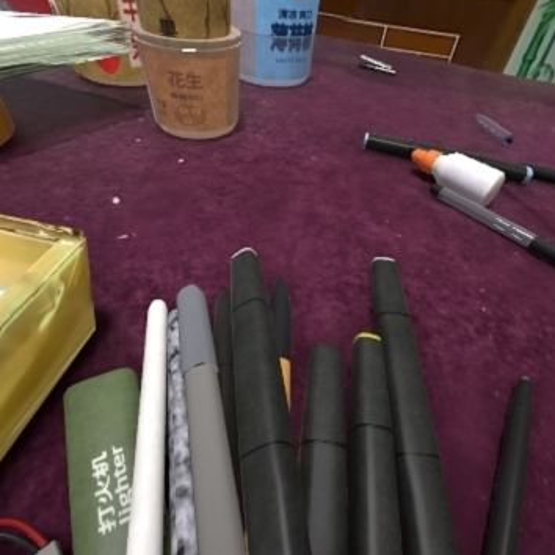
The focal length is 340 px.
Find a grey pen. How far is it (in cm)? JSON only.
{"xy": [209, 482], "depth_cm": 9.5}
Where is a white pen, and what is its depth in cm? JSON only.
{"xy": [145, 535], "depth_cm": 8.5}
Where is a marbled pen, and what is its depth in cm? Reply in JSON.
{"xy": [179, 453], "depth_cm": 10.6}
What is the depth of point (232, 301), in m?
0.149
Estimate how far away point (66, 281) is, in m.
0.119
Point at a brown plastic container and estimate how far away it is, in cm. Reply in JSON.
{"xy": [204, 96], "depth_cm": 26.2}
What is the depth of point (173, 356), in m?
0.133
